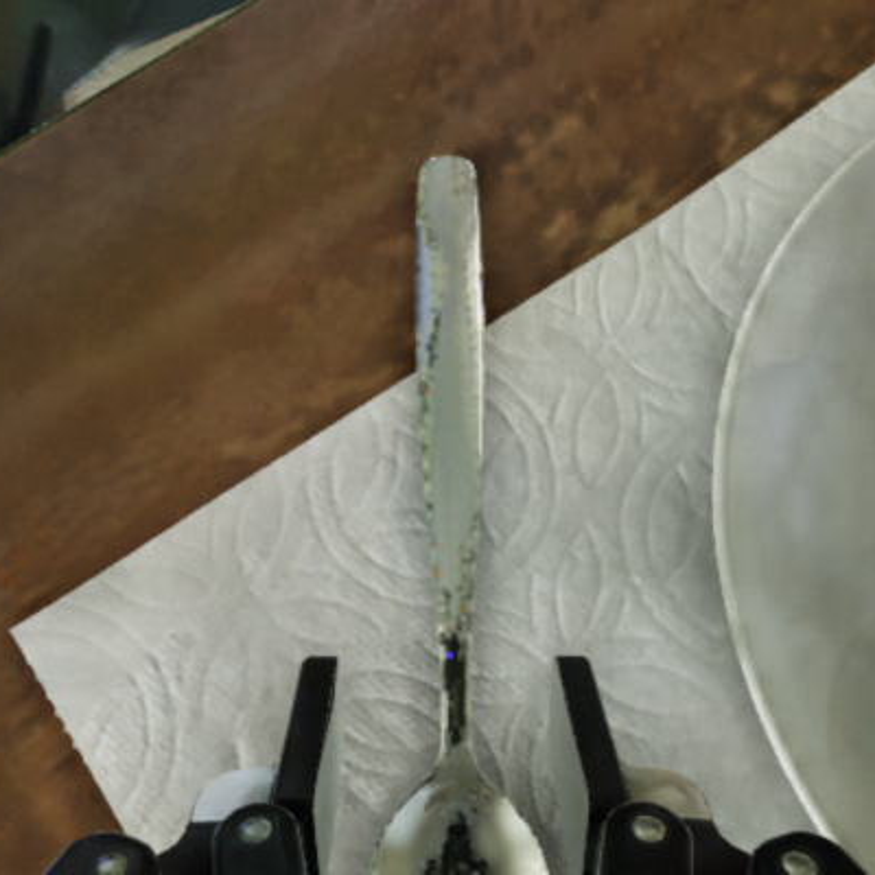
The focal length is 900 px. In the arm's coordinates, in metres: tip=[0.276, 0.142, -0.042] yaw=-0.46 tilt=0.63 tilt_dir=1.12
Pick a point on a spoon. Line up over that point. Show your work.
Spoon: pixel (464, 814)
Going straight down, the gripper lands at: (443, 688)
Offset right in the picture ≈ 0.004 m
Offset up in the picture ≈ -0.026 m
Picture right, in the arm's axes = (cos(yaw), sin(yaw)) = (cos(-0.46), sin(-0.46)) = (0.896, -0.444)
Picture up, in the arm's axes = (-sin(yaw), cos(yaw)) = (0.444, 0.896)
Move = offset right × picture right + offset up × picture up = 0.004 × (0.896, -0.444) + (-0.026) × (0.444, 0.896) = (-0.008, -0.025) m
Target = tip + move = (0.276, 0.142) + (-0.008, -0.025) = (0.268, 0.117) m
Distance to move = √((-0.008)² + (-0.025)²) = 0.026 m
Lined up before the move (within 0.02 m)? 0.026 ≥ 0.02, so no
